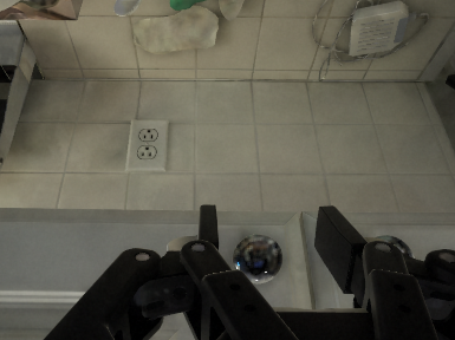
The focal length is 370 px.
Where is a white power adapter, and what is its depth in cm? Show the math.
Location: (383, 31)
Edge pixels: (351, 33), (411, 21)
Size in the image = sqrt((411 - 351)**2 + (33 - 21)**2) = 61 px
True size ~ 9.7 cm
Depth = focal length * true size / size in the image = 370 * 9.7 / 61 = 58.8 cm
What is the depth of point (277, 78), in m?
0.735
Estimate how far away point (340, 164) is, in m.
0.642
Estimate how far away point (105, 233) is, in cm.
23.9
